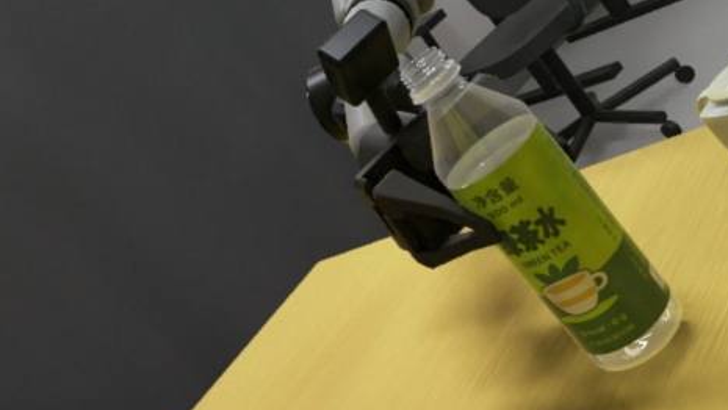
depth reading for the green tea bottle at pixel (481, 165) (m): 0.52
the point at (647, 312) observed depth (m): 0.55
distant one of the point at (428, 244), the point at (327, 91): point at (327, 91)
estimated depth of the point at (622, 348) (m): 0.56
